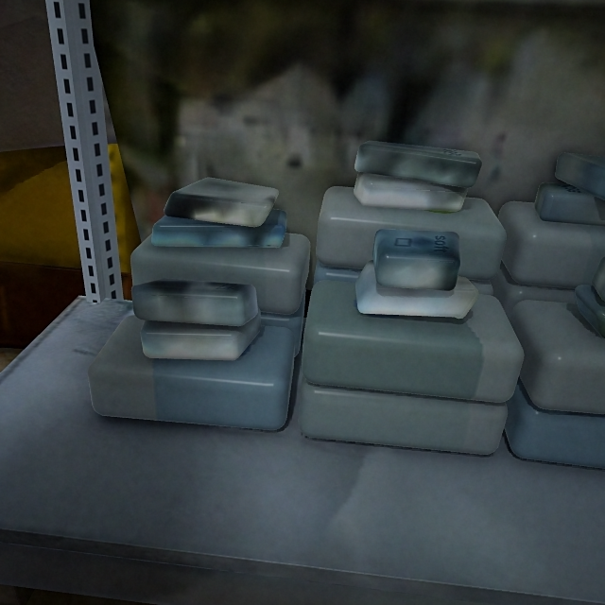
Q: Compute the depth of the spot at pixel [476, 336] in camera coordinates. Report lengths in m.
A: 0.399
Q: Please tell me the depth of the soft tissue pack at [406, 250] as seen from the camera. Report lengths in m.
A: 0.388
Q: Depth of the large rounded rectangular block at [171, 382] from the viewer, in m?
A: 0.428
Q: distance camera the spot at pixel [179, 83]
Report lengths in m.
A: 0.528
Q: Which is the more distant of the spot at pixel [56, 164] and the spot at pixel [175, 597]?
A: spot at pixel [56, 164]
